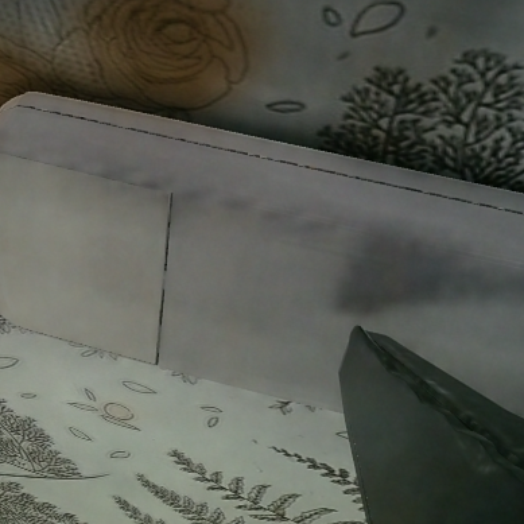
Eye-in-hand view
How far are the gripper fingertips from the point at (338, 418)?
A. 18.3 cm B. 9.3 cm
B.
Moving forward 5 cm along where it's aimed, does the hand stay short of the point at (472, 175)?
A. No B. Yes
A.
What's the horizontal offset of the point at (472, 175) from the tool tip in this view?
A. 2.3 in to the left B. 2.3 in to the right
B.
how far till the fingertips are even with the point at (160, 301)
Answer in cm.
1.8 cm.
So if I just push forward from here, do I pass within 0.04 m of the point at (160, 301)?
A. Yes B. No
A.
